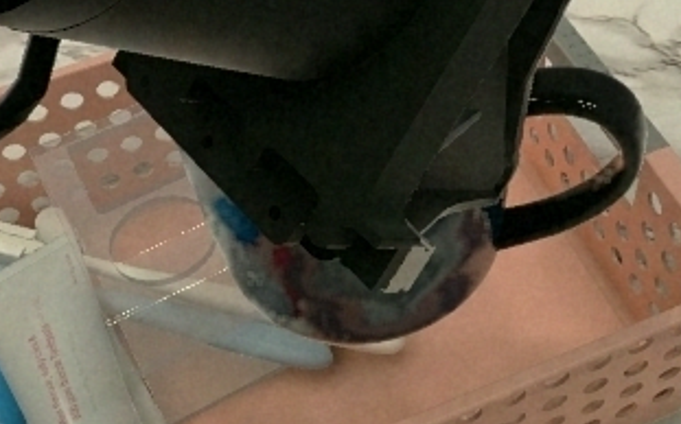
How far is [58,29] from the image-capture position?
119 millimetres

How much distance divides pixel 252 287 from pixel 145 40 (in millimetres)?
158

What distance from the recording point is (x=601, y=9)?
525 mm

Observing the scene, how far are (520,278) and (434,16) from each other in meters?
0.292

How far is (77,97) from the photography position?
53.7cm

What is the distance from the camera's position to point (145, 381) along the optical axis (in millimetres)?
417

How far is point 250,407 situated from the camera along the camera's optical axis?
15.82 inches

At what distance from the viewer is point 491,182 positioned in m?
0.239

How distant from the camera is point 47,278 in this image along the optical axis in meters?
0.418

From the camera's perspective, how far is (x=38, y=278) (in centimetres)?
42.0

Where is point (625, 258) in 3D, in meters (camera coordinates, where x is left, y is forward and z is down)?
(-0.111, 0.387, 0.018)

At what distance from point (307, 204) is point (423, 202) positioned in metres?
0.053

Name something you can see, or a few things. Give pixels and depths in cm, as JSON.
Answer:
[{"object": "white toothbrush head cover", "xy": [14, 252], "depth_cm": 43.2}]

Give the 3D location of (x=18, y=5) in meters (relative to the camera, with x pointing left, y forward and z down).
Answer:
(0.033, 0.110, -0.022)

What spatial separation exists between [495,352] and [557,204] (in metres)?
0.138
